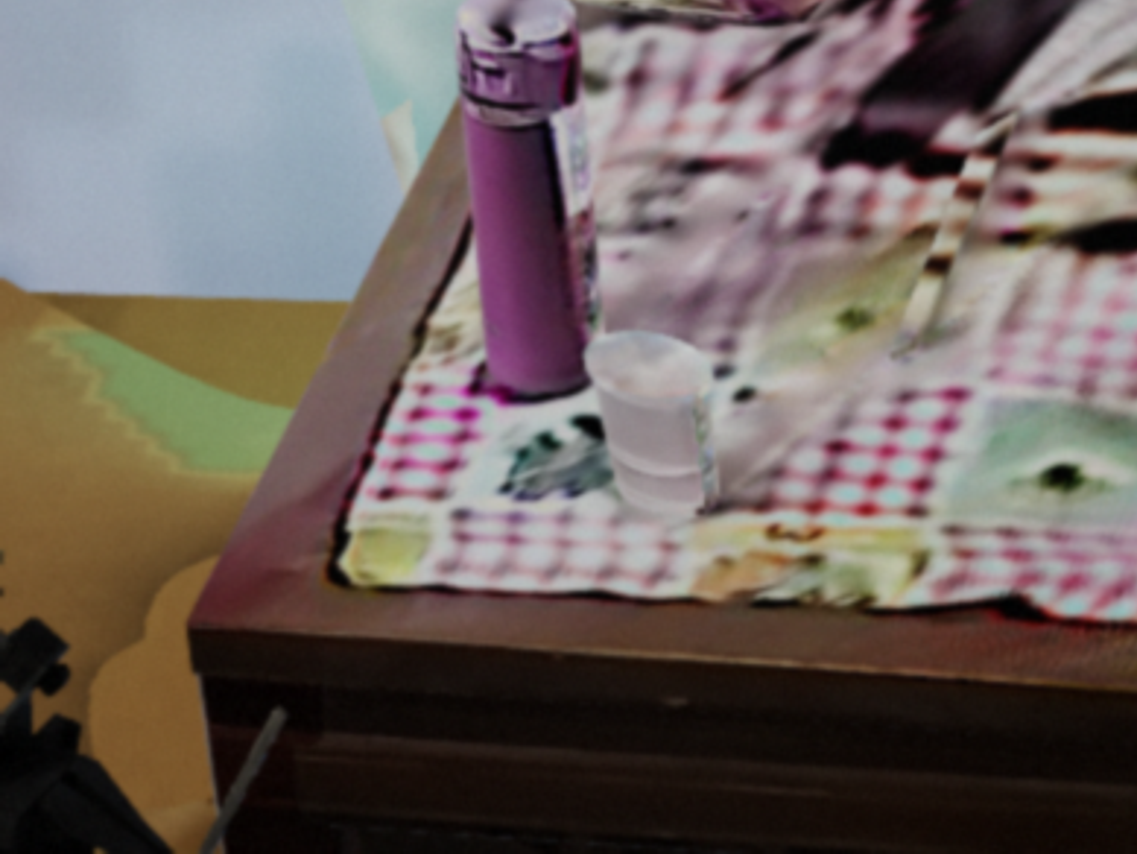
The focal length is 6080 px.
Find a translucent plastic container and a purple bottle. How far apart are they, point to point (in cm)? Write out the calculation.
Translucent plastic container: at (656, 390), depth ≈ 313.5 cm
Purple bottle: at (533, 276), depth ≈ 326.0 cm
Difference across the image ≈ 9.0 cm
Depth difference = 326.0 - 313.5 = 12.5 cm
Total distance = √(difference across the image² + depth difference²) = √(9.0² + 12.5²) = 15.4 cm
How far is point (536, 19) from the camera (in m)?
3.20
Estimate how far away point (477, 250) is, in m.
3.28
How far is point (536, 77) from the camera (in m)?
3.20
